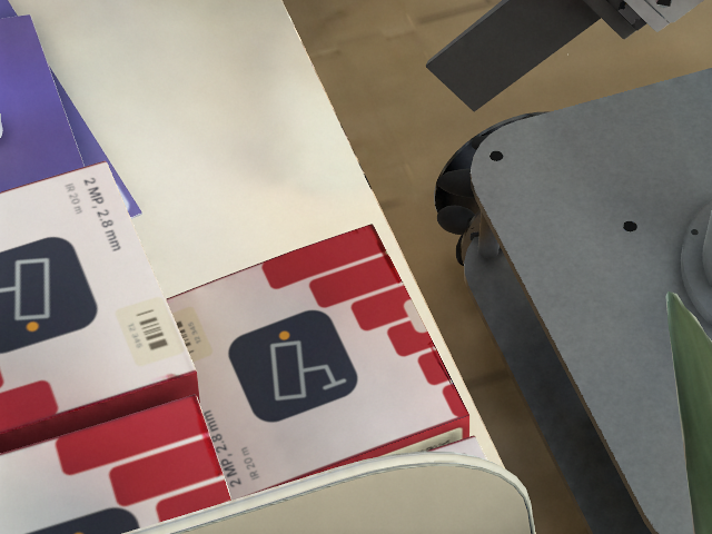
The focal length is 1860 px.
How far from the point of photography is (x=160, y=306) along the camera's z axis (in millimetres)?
622

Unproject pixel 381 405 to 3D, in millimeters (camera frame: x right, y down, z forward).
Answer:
(9, 52, 695)

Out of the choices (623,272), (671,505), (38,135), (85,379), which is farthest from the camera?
(623,272)

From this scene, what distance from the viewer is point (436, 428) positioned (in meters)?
0.689

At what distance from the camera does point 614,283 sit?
159.2 cm

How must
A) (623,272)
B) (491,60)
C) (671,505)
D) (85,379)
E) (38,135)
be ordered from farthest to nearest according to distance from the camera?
(623,272) > (671,505) > (38,135) > (491,60) > (85,379)

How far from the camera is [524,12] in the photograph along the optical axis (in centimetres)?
66.8

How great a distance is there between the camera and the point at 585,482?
1630 mm

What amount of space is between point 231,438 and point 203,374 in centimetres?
3.2

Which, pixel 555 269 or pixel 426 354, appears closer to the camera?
pixel 426 354

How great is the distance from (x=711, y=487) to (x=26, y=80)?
2.121 ft

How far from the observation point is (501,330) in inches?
68.16

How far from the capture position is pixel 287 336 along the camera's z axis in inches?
28.18

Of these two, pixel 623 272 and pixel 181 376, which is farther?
pixel 623 272

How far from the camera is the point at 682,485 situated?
1.468m

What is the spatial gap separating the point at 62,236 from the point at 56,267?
0.014 m

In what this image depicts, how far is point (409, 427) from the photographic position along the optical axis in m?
0.688

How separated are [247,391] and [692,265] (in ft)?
3.106

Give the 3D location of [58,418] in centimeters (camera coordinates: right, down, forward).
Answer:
(-9.5, 4.9, 59.6)

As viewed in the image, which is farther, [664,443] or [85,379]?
[664,443]

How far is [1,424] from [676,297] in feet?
0.743

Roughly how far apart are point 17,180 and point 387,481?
606mm

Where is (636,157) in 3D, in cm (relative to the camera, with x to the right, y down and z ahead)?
(25.4, -9.9, 168.1)
